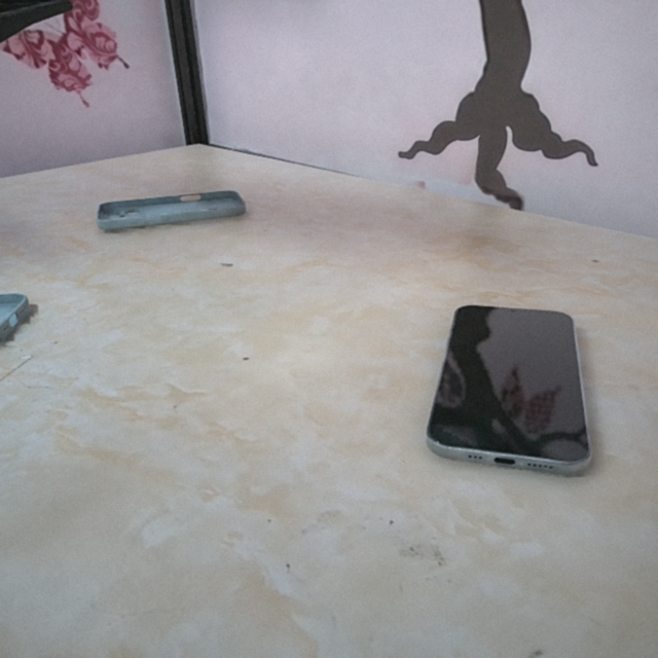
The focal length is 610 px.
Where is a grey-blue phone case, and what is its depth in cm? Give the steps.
Location: (157, 213)
Opposite edges: (95, 217), (244, 201)
Apparent size = √((244 − 95)² + (217 − 201)²) = 150 px
Real size ≈ 15.7 cm
Depth = focal length × real size ÷ apparent size = 610 × 15.7 ÷ 150 = 63.8 cm
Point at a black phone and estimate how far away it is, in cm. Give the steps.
Location: (520, 366)
Opposite edges: (439, 376), (584, 396)
Apparent size = √((584 − 439)² + (396 − 376)²) = 146 px
Real size ≈ 7.1 cm
Depth = focal length × real size ÷ apparent size = 610 × 7.1 ÷ 146 = 29.7 cm
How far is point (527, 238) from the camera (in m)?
0.538
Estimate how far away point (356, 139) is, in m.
0.827
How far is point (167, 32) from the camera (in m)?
1.014
